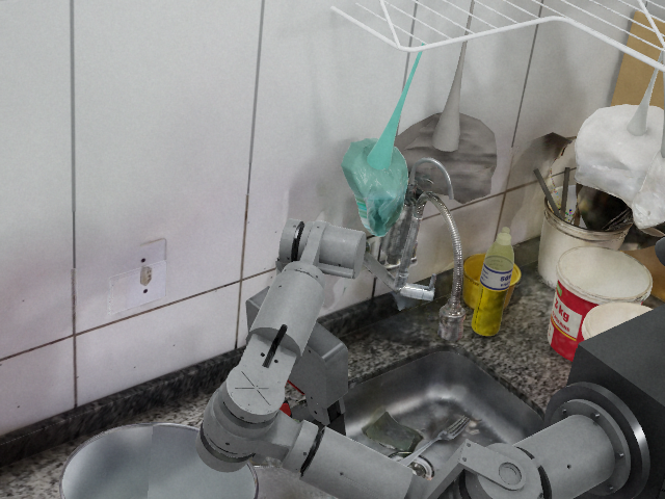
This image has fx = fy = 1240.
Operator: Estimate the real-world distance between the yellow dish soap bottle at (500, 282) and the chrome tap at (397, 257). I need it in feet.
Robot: 0.8
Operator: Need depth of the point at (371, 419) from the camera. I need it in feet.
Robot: 7.9
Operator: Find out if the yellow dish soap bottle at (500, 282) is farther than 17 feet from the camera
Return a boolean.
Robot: false
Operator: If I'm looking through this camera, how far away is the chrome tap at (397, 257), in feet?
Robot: 7.5
